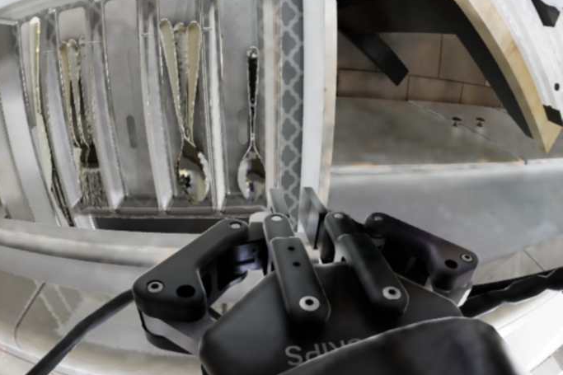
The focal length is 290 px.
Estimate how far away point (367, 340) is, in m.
0.039
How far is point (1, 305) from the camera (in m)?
0.144
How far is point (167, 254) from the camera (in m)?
0.221
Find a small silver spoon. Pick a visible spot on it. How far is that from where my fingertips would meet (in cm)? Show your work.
Where the fingertips would meet: pixel (289, 201), depth: about 17.2 cm
Small silver spoon: pixel (250, 185), depth: about 33.7 cm
Forward = object depth - fingertip depth = 33.7 - 17.2 = 16.5 cm
Right of the fingertips: about -2.2 cm
Down from the fingertips: about 0.8 cm
Straight-line distance = sqrt(forward^2 + right^2 + down^2) = sqrt(16.5^2 + (-2.2)^2 + 0.8^2) = 16.7 cm
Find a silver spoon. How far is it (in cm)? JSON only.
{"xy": [191, 161], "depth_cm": 31.6}
